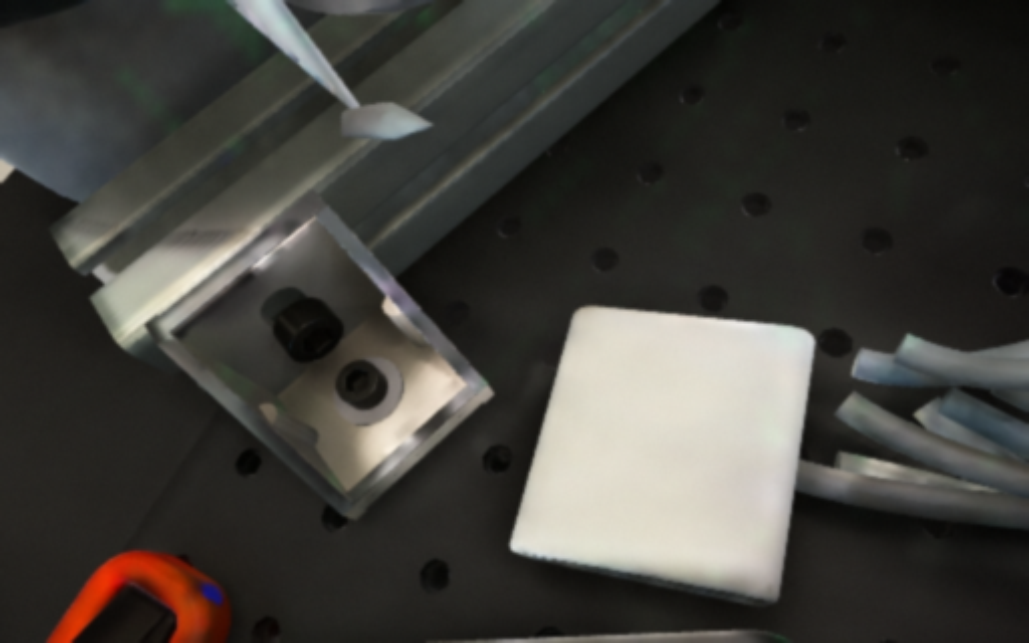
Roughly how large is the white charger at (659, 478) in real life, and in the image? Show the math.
Real size: about 4.5 cm
Edges: (642, 582), (687, 315)
Size in the image = sqrt((687 - 642)^2 + (582 - 315)^2) = 271 px
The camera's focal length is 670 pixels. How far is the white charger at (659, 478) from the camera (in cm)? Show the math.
Depth = focal length * real size / size in the image = 670 * 4.5 / 271 = 11.1 cm
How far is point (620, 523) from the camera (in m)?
0.11
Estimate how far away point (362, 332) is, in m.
0.15
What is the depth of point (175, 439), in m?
0.17
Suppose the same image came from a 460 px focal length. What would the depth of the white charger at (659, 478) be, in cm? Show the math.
Depth = focal length * real size / size in the image = 460 * 4.5 / 271 = 7.6 cm
